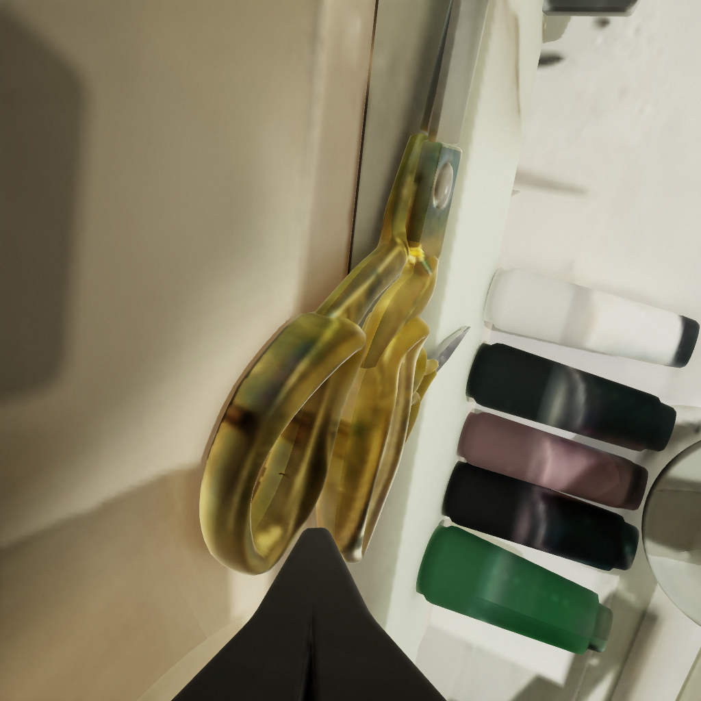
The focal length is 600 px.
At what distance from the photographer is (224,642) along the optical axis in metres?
0.156

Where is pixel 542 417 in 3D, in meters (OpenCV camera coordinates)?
(0.117, 0.041, 0.364)

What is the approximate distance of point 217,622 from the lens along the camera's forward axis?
0.151 meters

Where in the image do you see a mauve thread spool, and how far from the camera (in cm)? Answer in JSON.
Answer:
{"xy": [540, 466], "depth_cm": 38.6}

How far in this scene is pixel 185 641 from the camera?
139mm

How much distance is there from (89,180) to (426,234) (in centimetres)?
11.5

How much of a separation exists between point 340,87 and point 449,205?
6.4 cm

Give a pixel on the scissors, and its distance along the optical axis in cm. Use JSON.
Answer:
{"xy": [359, 400], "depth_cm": 17.1}

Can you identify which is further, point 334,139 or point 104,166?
point 334,139

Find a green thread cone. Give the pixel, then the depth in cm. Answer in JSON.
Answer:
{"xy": [449, 576], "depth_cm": 39.2}

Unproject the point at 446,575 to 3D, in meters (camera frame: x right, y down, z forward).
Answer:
(0.063, 0.147, 0.393)

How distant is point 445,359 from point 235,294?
0.595 ft

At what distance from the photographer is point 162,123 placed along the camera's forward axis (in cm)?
9.1

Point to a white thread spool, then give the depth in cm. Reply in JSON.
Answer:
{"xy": [647, 326], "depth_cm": 33.2}

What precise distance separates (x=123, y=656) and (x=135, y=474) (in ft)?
0.133

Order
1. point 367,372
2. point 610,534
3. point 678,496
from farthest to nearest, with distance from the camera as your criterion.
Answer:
point 610,534, point 678,496, point 367,372

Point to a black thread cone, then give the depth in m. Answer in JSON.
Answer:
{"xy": [536, 510], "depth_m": 0.391}

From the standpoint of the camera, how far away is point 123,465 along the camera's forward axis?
103mm

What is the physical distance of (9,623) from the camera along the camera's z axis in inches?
3.52

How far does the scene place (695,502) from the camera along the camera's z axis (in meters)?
0.345

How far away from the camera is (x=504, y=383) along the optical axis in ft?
1.199

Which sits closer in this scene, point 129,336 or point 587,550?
point 129,336
